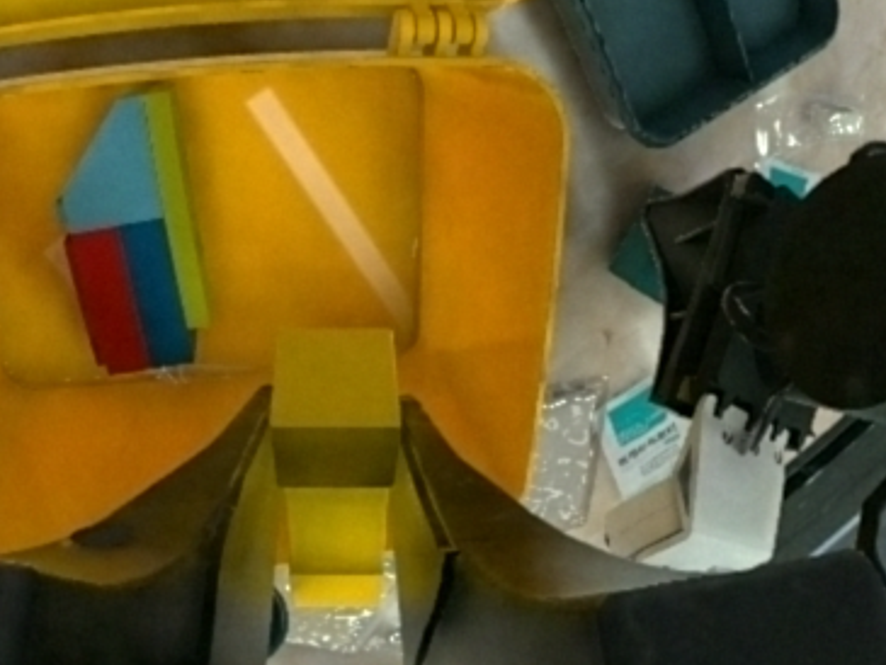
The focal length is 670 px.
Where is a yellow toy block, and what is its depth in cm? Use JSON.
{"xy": [336, 498], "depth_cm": 14.5}
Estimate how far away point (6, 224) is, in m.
0.269
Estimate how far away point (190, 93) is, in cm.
26.4
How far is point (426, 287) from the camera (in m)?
0.306
